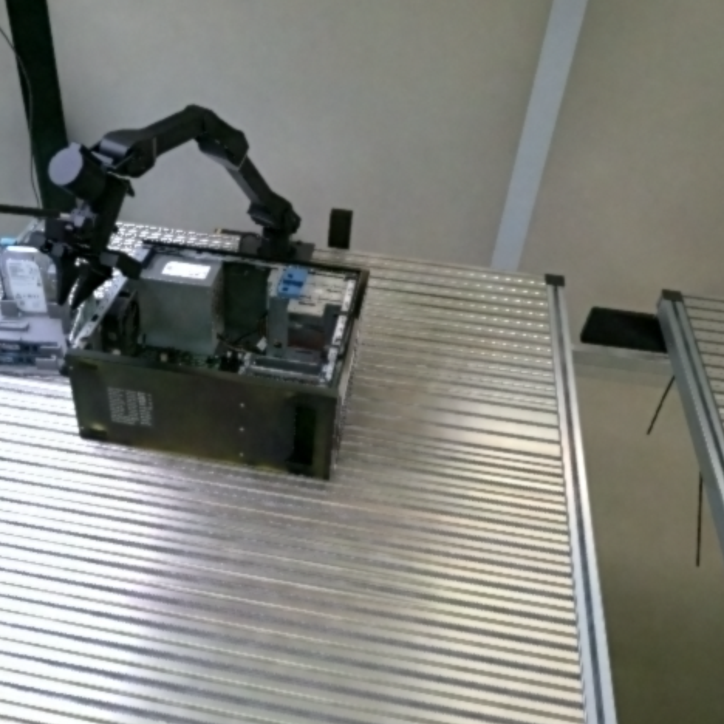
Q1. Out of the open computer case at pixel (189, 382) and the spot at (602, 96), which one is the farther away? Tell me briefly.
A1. The more distant is the spot at (602, 96).

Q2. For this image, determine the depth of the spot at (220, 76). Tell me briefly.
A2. Somewhere near 7.8 ft.

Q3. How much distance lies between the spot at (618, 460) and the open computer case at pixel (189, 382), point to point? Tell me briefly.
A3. roughly 5.7 ft

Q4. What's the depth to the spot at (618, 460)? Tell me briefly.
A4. 8.4 ft from the camera.

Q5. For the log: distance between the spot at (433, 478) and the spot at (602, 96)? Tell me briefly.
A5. Looks like 4.8 ft.

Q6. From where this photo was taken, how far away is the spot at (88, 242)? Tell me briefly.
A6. I'd estimate 3.9 ft.

